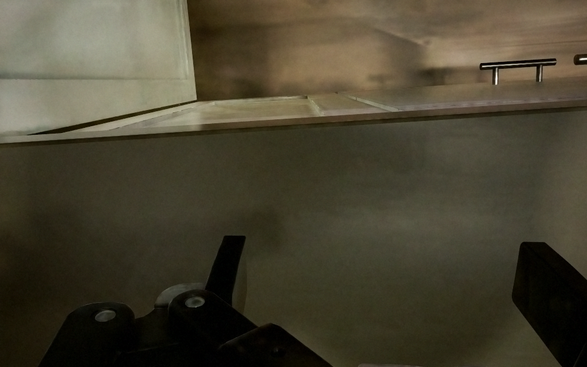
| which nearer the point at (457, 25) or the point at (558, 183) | The point at (558, 183) |
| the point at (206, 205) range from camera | 24 cm |
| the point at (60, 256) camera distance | 24 cm |
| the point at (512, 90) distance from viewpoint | 62 cm |
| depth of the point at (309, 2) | 110 cm |
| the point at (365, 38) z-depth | 112 cm |
